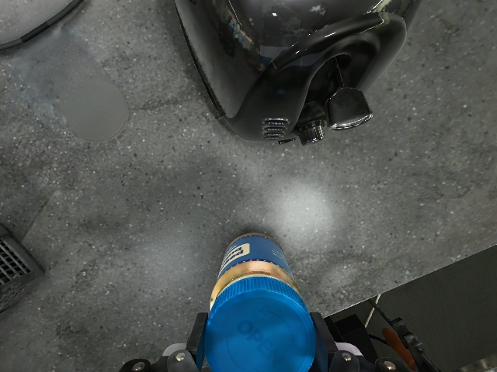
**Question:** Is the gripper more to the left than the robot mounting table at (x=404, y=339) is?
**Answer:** yes

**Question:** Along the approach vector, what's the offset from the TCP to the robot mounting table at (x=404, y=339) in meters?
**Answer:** 0.176

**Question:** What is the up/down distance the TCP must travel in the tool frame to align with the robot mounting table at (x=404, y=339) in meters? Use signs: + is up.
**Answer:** -0.143

